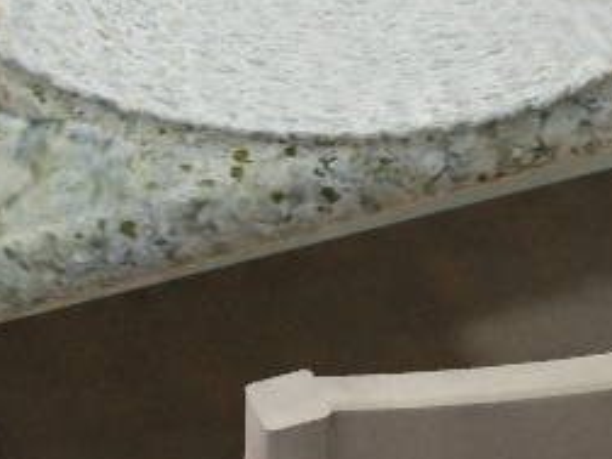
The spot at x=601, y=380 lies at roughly 6.7 ft from the camera.
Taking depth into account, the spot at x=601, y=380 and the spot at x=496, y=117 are 0.9 ft apart.
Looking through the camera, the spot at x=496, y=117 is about 7.5 ft away.
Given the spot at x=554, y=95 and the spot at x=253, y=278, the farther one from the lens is the spot at x=253, y=278.
